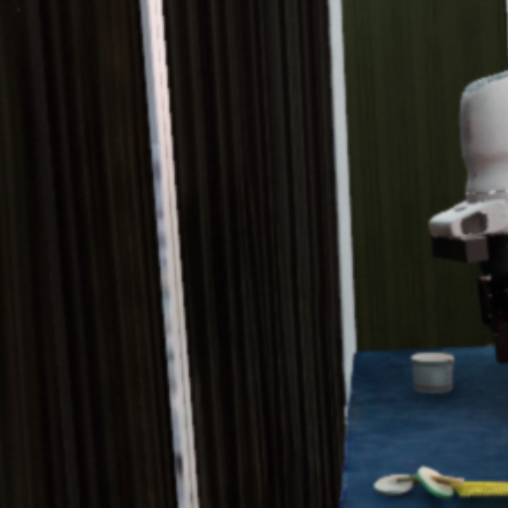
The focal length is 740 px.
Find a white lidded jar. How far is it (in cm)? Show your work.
Position in the image: (433, 381)
Endpoints: (412, 379), (451, 379)
Span in pixels = 451 - 412 = 39 px
True span: about 5.2 cm
Distance = focal length * true span / span in pixels = 740 * 5.2 / 39 = 98.7 cm
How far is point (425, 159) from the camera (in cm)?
253.8
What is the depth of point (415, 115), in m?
2.524
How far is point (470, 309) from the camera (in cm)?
255.1
